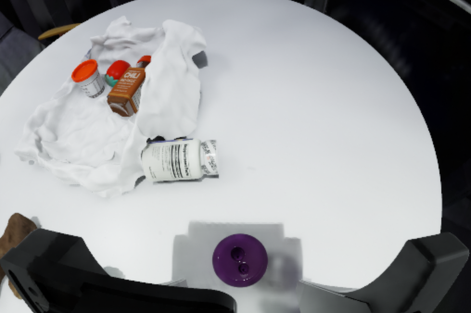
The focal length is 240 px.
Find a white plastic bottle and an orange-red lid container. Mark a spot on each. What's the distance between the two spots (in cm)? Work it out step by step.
White plastic bottle: at (161, 156), depth ≈ 24.3 cm
Orange-red lid container: at (94, 86), depth ≈ 32.9 cm
Gap across the image ≈ 20.3 cm
Depth gap = 32.9 - 24.3 = 8.6 cm
Distance = √(gap across the image² + depth gap²) = √(20.3² + 8.6²) = 22.0 cm
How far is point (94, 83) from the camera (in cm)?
32.6
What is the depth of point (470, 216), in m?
0.95
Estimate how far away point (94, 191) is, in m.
0.25
